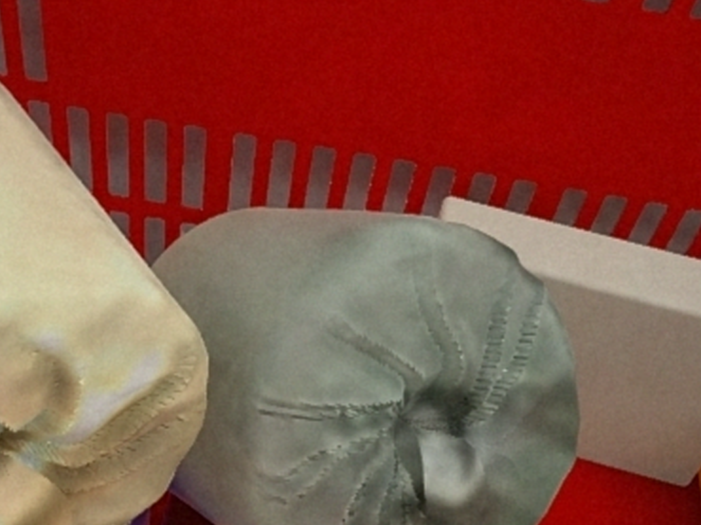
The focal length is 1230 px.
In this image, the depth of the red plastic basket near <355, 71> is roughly 42.6 cm.
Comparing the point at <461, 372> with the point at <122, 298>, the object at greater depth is the point at <461, 372>.
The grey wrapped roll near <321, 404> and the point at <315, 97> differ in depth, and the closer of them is the grey wrapped roll near <321, 404>.
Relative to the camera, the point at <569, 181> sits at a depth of 45.4 cm.
